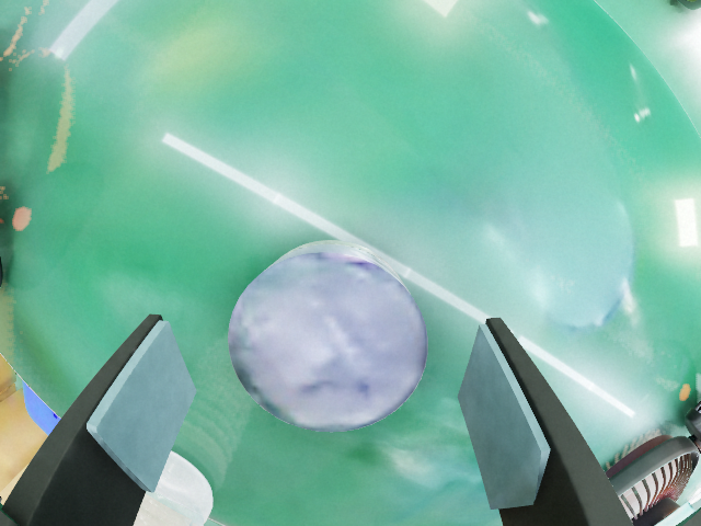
Tell me how far into the scene the point at (404, 239) sits, measured from the camera. [centimeters] Answer: 12
From the camera, how far is the point at (156, 121)? [centimeters] Answer: 11
From this vantage point, how far off is the point at (429, 118)? [centimeters] Answer: 11
Can you tell how far the point at (502, 250) is from the camera? [centimeters] Answer: 12
Is the separation between the point at (652, 452) and the camera under 6.5 cm? Reply YES or NO. Answer: NO.
Depth estimate for the point at (529, 112), please. [centimeters] Answer: 11
Compute the depth of the point at (268, 239) in camera coordinates. [centimeters] Answer: 12
